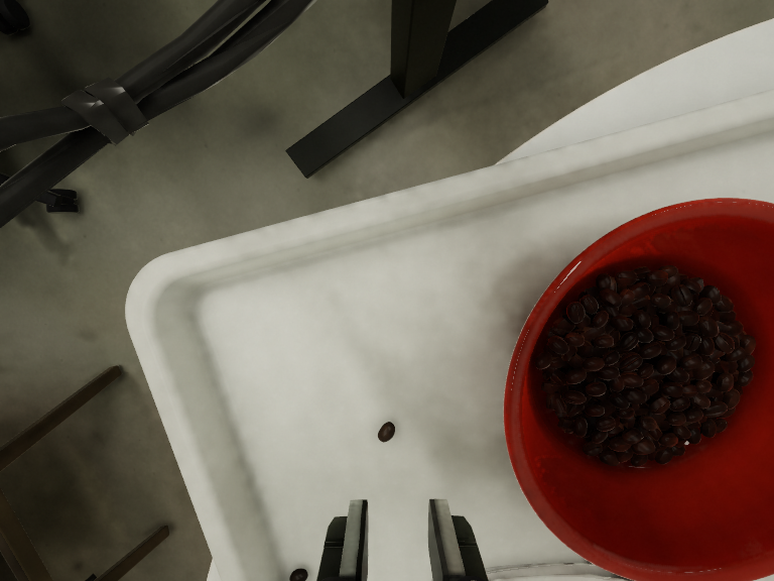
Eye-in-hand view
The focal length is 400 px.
How far must the end effector move forward until its tips are level with the beans @ (x=679, y=405)? 1.9in.
vertical gripper-frame offset to the beans @ (x=679, y=405)? 1.1in up.
Sideways adjustment for the beans @ (x=679, y=405)? 5.5in to the right.
How far should you strafe to line up with the spot at (x=238, y=347)? 3.3in to the left.
How far should you strafe to line up with the spot at (x=376, y=325)? 0.4in to the left.
